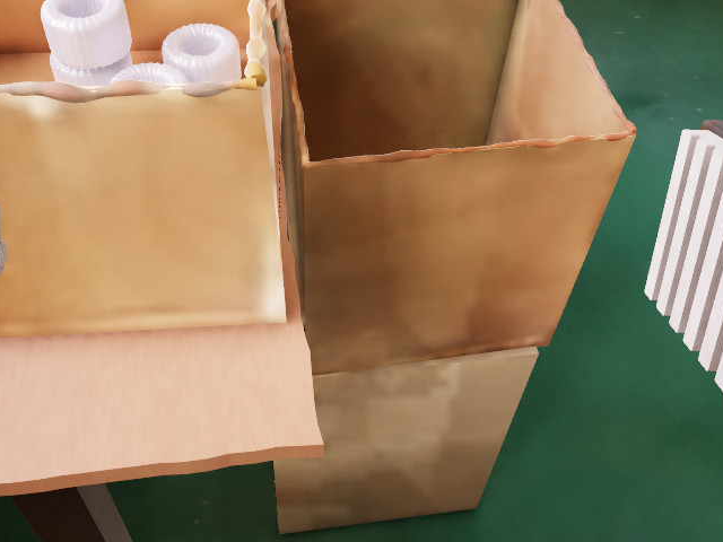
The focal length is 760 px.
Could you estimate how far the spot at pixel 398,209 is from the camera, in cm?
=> 66.1 cm
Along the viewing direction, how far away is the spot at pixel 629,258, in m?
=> 1.565 m
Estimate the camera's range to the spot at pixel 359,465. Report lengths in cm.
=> 101.9 cm
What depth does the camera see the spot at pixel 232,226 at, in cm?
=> 44.3 cm
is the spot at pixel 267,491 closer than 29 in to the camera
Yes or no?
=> No
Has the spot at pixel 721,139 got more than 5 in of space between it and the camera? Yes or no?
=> No
